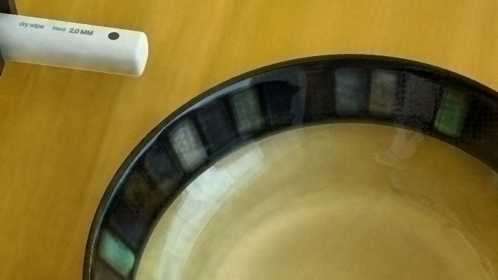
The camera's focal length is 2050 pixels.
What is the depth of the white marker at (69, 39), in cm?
86.6
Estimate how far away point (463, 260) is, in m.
0.823
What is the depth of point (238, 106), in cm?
82.1
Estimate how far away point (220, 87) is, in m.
0.815
